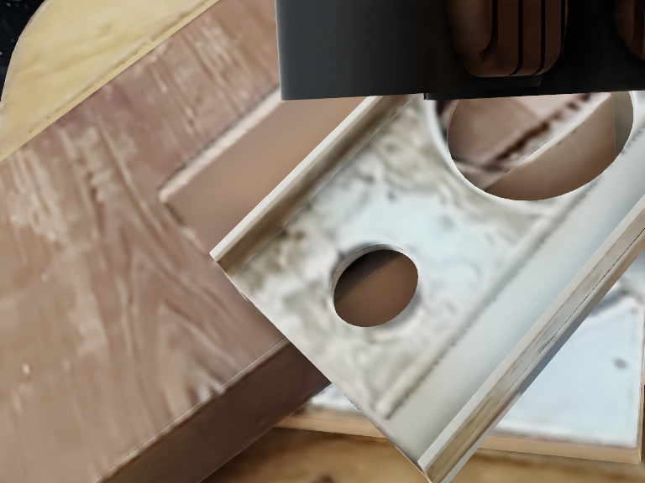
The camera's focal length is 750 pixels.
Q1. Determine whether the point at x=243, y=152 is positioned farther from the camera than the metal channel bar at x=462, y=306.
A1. yep

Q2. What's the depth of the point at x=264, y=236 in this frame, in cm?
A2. 15 cm

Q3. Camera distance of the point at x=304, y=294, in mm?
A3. 150 mm

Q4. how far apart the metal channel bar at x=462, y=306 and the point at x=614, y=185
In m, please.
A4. 0.04 m

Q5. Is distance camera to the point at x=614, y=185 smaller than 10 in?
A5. yep

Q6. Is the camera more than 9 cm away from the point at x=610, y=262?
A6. yep

